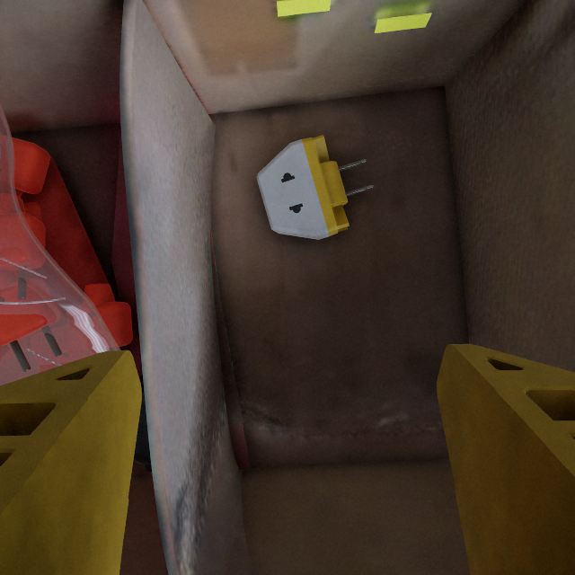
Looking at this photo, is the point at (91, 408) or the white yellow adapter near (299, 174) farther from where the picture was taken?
The white yellow adapter near (299, 174).
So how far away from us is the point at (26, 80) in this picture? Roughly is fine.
Roughly 23cm.
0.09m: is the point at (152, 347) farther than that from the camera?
Yes.
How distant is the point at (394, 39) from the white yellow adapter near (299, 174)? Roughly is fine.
Roughly 8cm.
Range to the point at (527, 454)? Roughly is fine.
Roughly 6cm.
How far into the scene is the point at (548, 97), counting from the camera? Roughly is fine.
Roughly 18cm.
